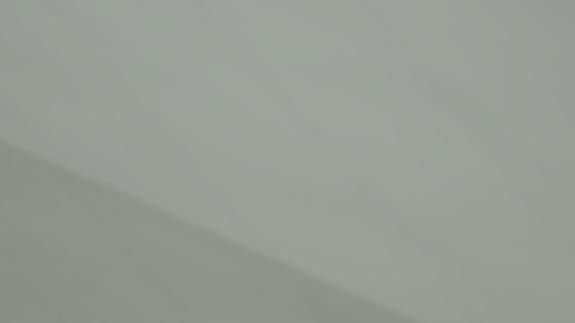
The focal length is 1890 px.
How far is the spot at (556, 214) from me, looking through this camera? 0.26 meters
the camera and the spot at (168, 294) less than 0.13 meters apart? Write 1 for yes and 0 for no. 0
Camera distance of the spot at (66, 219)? 0.30 meters
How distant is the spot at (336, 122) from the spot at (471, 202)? 0.02 meters
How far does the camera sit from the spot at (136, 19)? 0.27 meters
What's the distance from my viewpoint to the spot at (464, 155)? 0.26 meters
